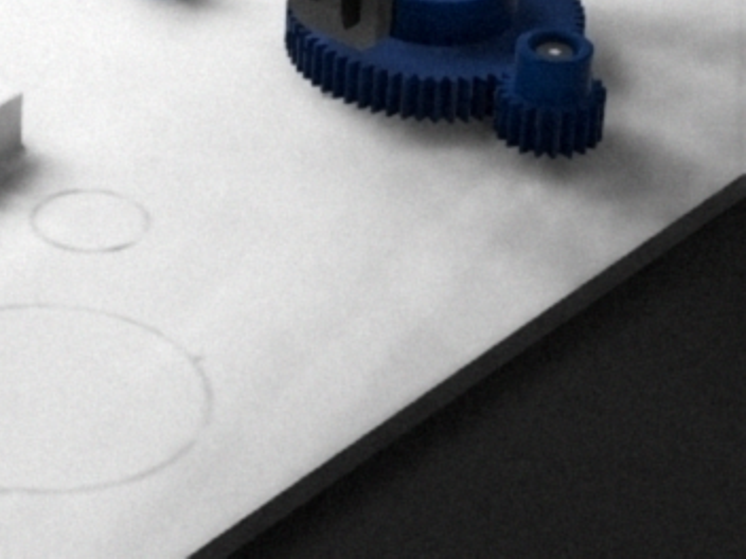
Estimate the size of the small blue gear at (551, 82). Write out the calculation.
Physical size ~ 2.5 cm
Edge pixels: (546, 152), (556, 27)
Size in the image = sqrt((556 - 546)**2 + (152 - 27)**2) = 125 px
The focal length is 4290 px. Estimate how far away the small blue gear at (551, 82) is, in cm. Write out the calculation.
Distance = focal length * physical size / size in the image = 4290 * 2.5 / 125 = 85.8 cm
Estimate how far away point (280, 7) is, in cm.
91.7
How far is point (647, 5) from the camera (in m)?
0.92
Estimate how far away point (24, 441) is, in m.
0.77
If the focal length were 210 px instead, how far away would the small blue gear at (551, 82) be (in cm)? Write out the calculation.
Distance = focal length * physical size / size in the image = 210 * 2.5 / 125 = 4.2 cm
